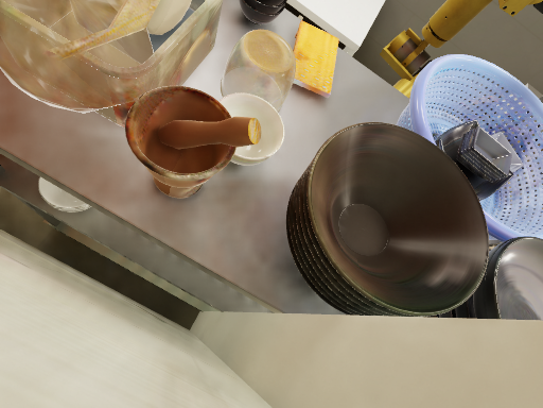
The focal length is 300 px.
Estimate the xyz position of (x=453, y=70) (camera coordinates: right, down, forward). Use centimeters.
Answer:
(37.5, -27.5, 61.3)

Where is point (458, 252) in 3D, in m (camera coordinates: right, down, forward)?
(0.236, 0.061, 0.375)

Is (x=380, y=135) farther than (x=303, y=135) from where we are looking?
No

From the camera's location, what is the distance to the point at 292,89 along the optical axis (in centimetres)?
61.1

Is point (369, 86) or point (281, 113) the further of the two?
point (369, 86)

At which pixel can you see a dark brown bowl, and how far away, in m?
[368, 171], 0.427 m

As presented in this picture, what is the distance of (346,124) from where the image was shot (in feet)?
2.063

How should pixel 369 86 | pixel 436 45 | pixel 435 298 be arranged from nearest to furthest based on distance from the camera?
pixel 435 298 < pixel 369 86 < pixel 436 45

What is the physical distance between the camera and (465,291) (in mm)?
333

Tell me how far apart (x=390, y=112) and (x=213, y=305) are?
0.731m

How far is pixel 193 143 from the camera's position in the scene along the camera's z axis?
1.225 feet

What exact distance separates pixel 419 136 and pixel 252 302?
737mm

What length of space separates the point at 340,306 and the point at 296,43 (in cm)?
53.0

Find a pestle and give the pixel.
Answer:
[237,130]

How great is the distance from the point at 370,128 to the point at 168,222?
1.040ft

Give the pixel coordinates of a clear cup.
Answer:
[272, 71]

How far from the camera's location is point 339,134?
0.369 meters

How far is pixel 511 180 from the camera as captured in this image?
2.252 feet

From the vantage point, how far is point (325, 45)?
649mm

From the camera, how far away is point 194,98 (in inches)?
15.24
